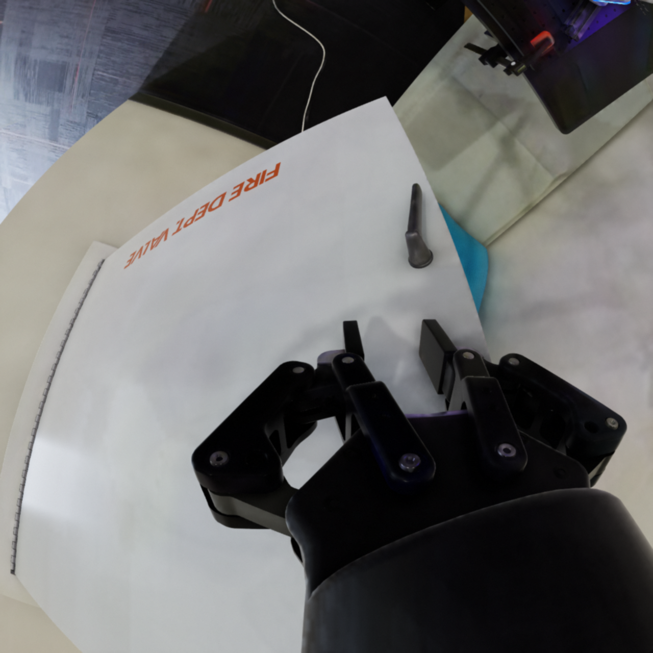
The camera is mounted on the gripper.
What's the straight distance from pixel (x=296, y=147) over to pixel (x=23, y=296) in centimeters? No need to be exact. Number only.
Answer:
62
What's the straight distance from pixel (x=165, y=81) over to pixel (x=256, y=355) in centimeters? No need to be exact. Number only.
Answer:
140
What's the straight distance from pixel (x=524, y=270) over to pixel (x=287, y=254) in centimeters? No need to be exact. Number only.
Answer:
106
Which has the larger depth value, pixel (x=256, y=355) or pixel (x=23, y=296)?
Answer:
pixel (x=23, y=296)
